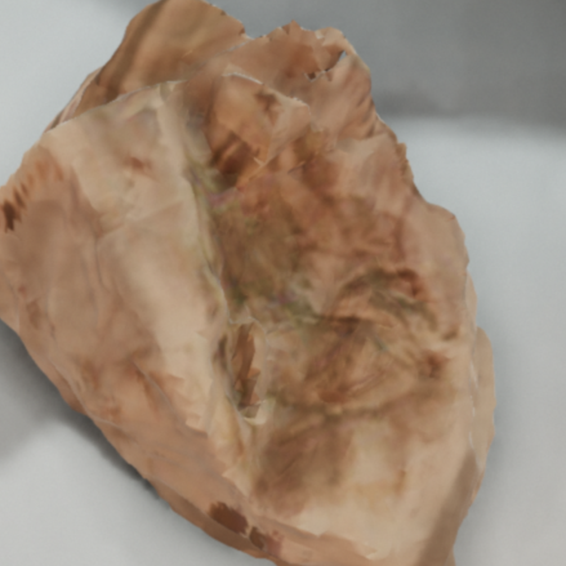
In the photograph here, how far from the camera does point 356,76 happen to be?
10.2 centimetres

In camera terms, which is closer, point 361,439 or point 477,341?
point 361,439

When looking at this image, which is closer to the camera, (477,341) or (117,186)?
(117,186)

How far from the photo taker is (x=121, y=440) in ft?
0.38

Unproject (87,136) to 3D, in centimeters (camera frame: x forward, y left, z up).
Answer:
(9.6, 1.9, 1.5)

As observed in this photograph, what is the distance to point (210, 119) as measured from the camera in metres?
0.10

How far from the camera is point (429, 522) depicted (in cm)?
10.8

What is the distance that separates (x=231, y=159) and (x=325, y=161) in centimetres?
1.2

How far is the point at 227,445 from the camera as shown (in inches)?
3.82

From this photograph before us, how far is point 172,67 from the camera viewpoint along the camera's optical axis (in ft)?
0.34

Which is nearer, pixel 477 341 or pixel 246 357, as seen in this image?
pixel 246 357

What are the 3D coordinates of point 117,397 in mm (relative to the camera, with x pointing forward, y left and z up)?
(103, 18, -12)

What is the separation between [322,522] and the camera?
10.0 centimetres

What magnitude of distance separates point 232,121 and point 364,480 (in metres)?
0.04

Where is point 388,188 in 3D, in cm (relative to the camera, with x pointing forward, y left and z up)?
(10.8, -1.2, 1.0)

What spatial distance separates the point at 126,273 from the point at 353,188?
0.03 m

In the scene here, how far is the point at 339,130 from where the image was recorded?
4.17 inches

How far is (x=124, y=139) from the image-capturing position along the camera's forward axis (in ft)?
0.31

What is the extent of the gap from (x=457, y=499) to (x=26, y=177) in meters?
0.06
